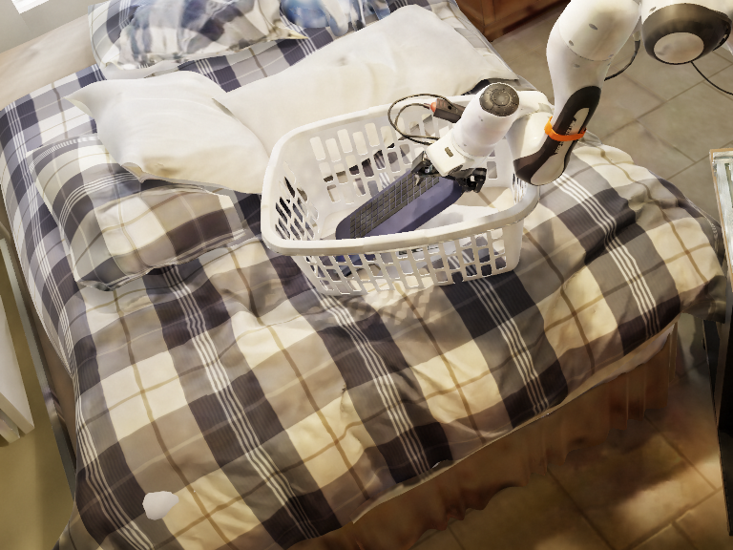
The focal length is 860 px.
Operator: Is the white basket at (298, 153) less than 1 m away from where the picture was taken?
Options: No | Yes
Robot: No
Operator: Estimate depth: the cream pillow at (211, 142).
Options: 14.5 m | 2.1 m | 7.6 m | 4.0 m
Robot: 2.1 m
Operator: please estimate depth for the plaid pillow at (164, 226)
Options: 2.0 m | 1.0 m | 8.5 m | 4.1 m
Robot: 2.0 m
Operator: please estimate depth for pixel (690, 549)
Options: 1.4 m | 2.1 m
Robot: 2.1 m
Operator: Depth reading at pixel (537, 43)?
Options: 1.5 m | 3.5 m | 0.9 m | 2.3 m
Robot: 3.5 m
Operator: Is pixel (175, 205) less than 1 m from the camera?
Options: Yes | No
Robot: No
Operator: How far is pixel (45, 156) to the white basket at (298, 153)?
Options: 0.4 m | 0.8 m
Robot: 0.8 m
